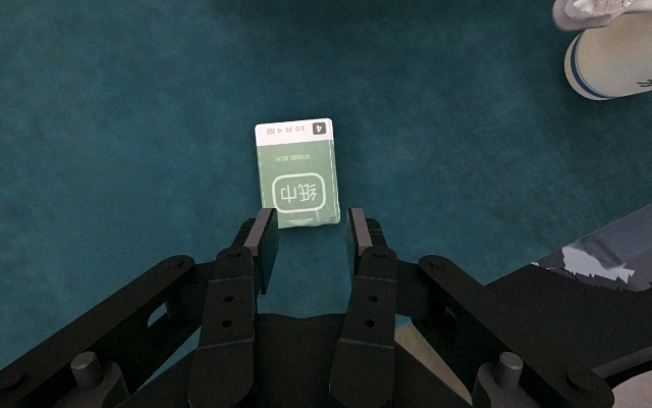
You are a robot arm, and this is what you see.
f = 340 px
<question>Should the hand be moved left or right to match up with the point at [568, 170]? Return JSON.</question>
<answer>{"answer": "right"}</answer>
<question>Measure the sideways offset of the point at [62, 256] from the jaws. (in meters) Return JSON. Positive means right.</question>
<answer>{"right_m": -0.195}</answer>
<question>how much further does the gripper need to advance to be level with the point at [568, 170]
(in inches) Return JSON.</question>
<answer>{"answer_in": 3.9}</answer>
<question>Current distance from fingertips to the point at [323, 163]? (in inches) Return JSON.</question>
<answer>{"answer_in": 3.3}</answer>
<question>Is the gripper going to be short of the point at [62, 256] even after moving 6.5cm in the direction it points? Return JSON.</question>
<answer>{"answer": true}</answer>
